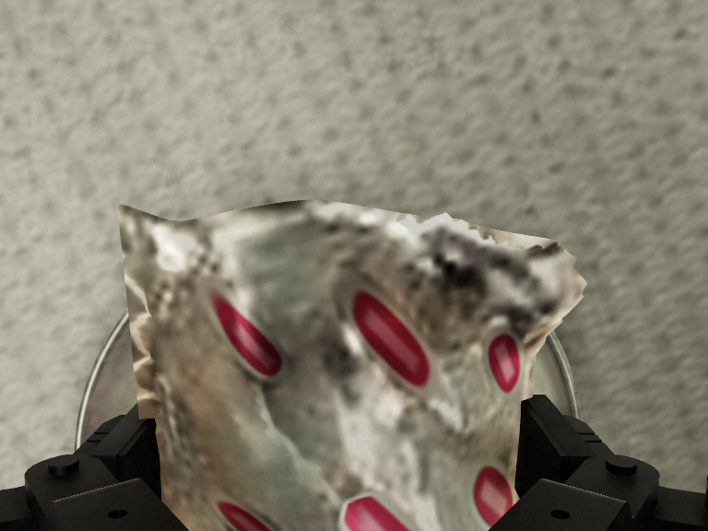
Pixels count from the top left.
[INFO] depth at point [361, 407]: 131 mm
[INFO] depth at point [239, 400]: 128 mm
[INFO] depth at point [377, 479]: 130 mm
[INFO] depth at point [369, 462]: 130 mm
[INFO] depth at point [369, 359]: 130 mm
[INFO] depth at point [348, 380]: 130 mm
